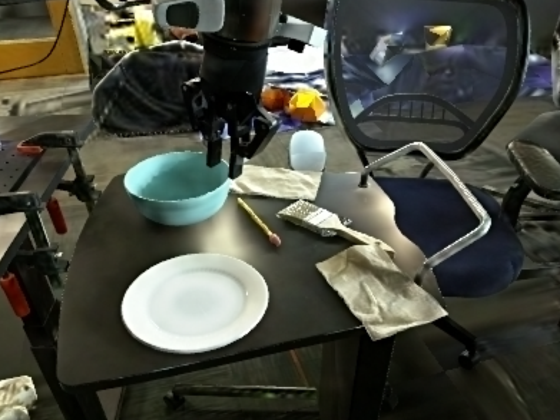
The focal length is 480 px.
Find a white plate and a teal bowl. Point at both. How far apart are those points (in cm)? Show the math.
White plate: at (201, 308), depth ≈ 62.3 cm
Teal bowl: at (179, 174), depth ≈ 85.4 cm
Difference in the image plane ≈ 23.4 cm
Depth difference = 85.4 − 62.3 = 23.1 cm
Distance = √(difference in the image plane² + depth difference²) = √(23.4² + 23.1²) = 32.9 cm
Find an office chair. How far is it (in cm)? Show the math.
Location: (381, 39)
Edge pixels: (325, 73), (525, 73)
Size in the image = 525 − 325 = 200 px
Physical size ≈ 52.4 cm
Distance = focal length × physical size / size in the image = 480 × 52.4 / 200 = 125.8 cm
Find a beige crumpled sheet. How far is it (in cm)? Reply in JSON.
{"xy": [378, 301], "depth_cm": 62.6}
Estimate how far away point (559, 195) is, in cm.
103.0
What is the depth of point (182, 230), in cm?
77.1
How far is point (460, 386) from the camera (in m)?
1.39
